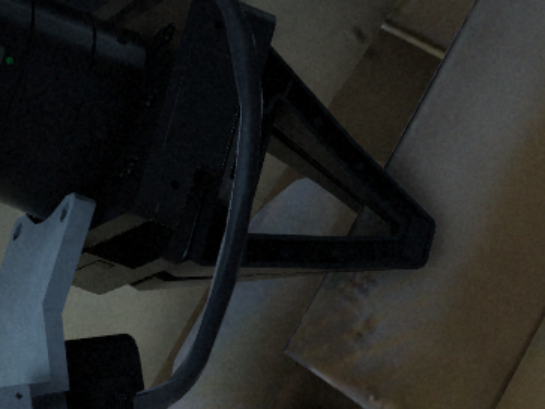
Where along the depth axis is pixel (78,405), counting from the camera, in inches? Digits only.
32.4
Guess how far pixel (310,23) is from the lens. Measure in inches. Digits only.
38.3
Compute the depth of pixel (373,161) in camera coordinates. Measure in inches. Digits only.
34.4
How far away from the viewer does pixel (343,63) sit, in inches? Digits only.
38.1
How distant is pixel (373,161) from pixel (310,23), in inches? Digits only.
4.4
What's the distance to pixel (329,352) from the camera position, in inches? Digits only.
34.1
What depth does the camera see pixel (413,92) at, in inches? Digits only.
37.7
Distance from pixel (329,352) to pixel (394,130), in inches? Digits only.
4.3
